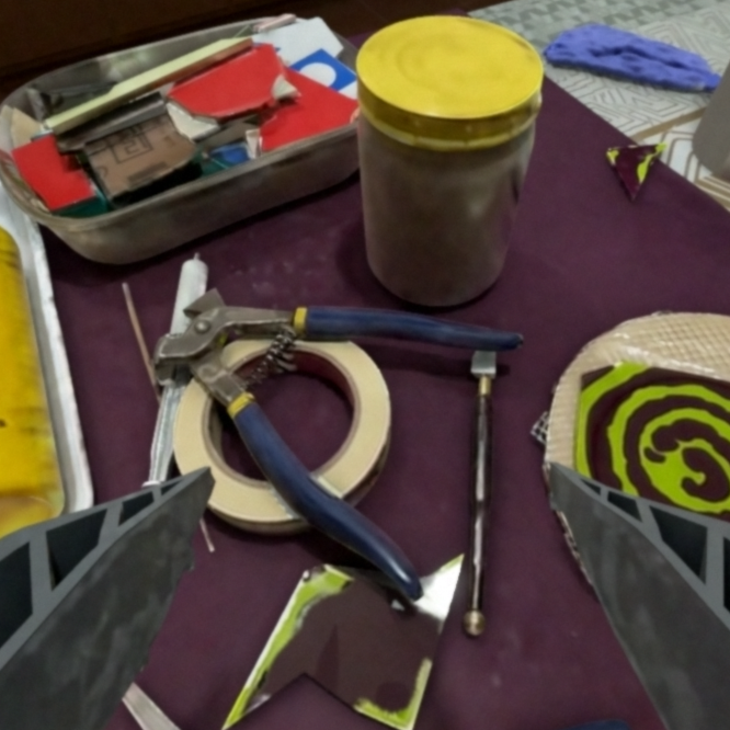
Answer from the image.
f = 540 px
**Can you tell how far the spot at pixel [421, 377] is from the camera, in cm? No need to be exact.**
31

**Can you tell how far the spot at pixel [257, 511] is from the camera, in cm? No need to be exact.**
26

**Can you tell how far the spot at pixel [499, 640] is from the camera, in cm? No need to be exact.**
25

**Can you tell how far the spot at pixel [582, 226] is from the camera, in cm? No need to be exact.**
37

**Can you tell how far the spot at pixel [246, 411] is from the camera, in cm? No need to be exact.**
27

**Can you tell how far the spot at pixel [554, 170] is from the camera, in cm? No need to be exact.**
40

